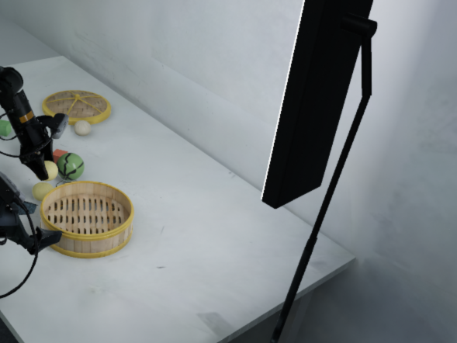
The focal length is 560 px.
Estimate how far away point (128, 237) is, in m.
1.336
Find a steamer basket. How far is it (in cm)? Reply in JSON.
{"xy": [82, 188], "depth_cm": 142.5}
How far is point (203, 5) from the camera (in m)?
1.544
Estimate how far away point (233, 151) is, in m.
1.637
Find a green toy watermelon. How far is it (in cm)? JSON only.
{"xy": [67, 161], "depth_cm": 147.0}
